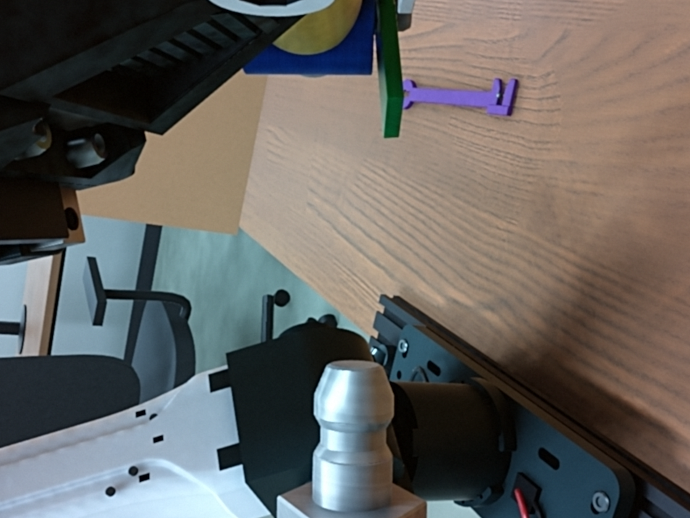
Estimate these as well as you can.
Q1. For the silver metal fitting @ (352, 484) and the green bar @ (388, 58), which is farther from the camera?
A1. The farther one is the green bar.

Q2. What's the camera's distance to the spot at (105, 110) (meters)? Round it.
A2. The depth is 0.15 meters.

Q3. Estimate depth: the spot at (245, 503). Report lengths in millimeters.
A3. Approximately 350 millimeters.

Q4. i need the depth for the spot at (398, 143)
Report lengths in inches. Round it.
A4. Maybe 24 inches.

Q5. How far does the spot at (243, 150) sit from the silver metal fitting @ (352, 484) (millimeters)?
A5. Around 831 millimeters, point to point.

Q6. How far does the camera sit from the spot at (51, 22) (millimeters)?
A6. The camera is 119 millimeters from the spot at (51, 22).

